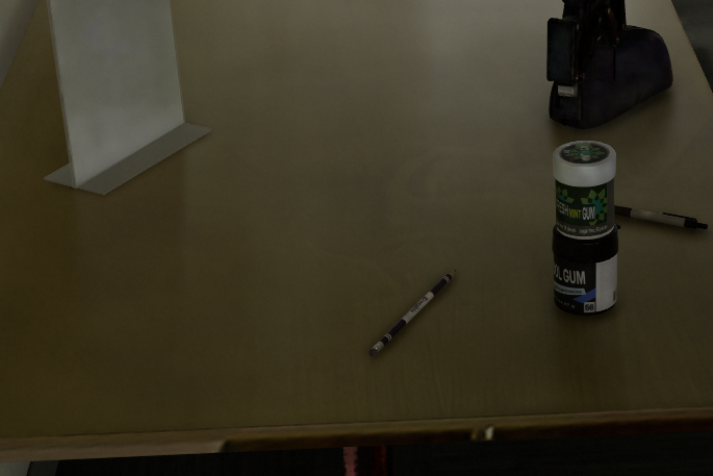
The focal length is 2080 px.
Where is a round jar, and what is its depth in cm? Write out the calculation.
Position in the image: (571, 217)
Edges: (556, 208), (614, 208)
Size in the image = 614 - 556 = 58 px
Real size ≈ 5.6 cm
Depth = focal length × real size / size in the image = 2080 × 5.6 / 58 = 200.8 cm
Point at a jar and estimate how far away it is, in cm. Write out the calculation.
Position in the image: (581, 292)
Edges: (554, 284), (616, 284)
Size in the image = 616 - 554 = 62 px
Real size ≈ 6.1 cm
Depth = focal length × real size / size in the image = 2080 × 6.1 / 62 = 204.6 cm
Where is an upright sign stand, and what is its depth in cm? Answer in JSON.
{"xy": [125, 117], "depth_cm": 244.8}
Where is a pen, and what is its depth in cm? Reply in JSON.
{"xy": [659, 217], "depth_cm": 221.7}
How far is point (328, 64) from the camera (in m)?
2.706
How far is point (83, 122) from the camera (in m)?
2.386
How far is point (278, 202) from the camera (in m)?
2.323
